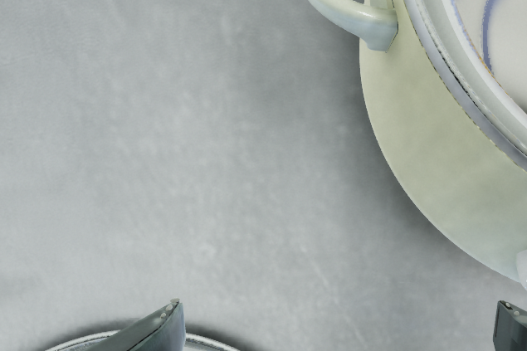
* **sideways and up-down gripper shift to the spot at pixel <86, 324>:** Left by 13.1 cm; down by 8.7 cm.
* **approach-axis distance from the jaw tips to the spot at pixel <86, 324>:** 14.4 cm.
